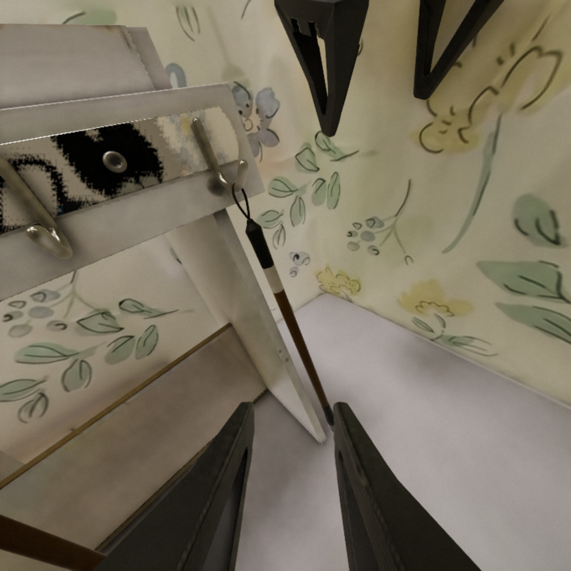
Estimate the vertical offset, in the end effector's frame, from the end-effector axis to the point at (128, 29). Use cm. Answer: up 15.4 centimetres
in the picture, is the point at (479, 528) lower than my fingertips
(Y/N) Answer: Y
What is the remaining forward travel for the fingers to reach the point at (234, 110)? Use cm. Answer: 9.1 centimetres
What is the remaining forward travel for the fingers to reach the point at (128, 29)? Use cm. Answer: 7.4 centimetres
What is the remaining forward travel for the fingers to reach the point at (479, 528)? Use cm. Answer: 3.7 centimetres
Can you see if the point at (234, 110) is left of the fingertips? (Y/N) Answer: Y
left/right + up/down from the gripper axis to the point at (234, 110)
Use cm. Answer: left 3.7 centimetres; up 12.8 centimetres
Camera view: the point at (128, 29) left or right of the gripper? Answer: left
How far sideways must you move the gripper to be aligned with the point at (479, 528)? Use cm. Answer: right 16.2 centimetres
